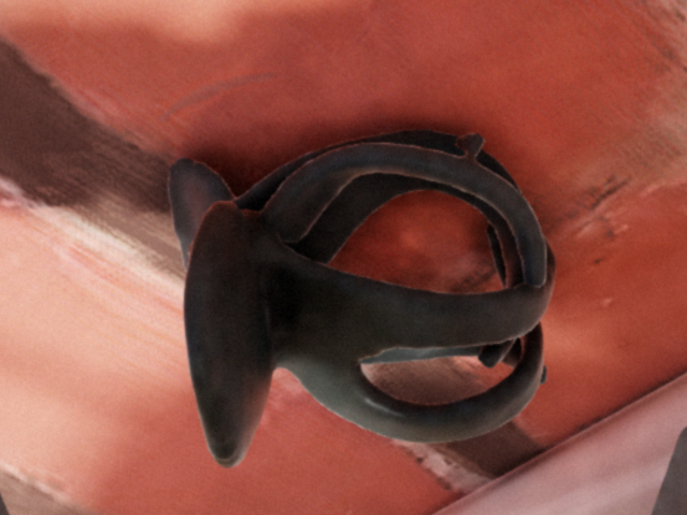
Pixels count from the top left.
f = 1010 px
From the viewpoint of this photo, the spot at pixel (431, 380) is 0.167 m away.
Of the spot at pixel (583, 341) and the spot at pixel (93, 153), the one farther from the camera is the spot at pixel (583, 341).
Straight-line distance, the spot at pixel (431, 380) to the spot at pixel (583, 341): 0.026 m.
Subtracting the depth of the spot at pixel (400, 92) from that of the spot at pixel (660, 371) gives 0.034 m.
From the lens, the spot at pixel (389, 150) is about 0.112 m away.
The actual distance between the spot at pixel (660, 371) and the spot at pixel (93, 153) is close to 0.096 m.
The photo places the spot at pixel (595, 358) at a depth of 0.163 m.
